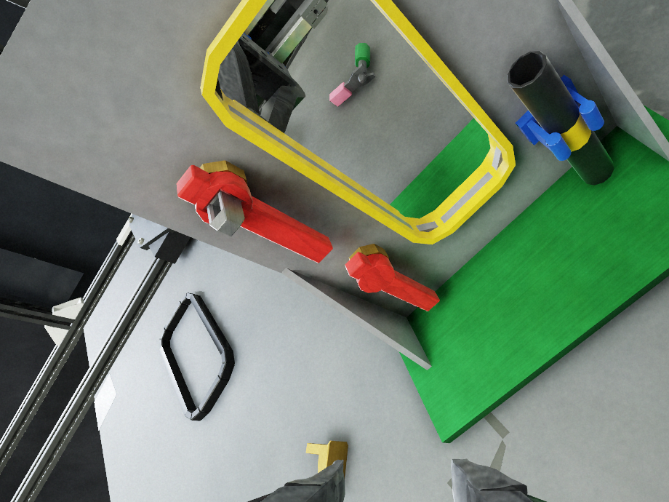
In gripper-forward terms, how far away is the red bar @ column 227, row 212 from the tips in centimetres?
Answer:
4 cm ahead.
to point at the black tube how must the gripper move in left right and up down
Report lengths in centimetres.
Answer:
6 cm right and 13 cm up should do it.
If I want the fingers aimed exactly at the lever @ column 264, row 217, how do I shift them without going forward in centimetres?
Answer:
That's 5 cm left and 8 cm up.
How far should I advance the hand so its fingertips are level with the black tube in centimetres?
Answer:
Approx. 7 cm.
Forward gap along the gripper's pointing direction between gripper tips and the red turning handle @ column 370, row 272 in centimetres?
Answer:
It's 10 cm.
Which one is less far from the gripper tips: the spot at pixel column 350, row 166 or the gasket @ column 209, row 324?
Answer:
The spot at pixel column 350, row 166, it's closer.
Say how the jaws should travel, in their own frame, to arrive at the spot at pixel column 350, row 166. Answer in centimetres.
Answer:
The TCP reaches the spot at pixel column 350, row 166 after a tool-frame translation of 4 cm left, 11 cm up and 29 cm forward.
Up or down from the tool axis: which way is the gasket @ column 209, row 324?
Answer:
In gripper coordinates, the vertical direction toward the gasket @ column 209, row 324 is down.
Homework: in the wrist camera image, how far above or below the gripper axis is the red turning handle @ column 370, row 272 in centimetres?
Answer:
Just 5 cm up.
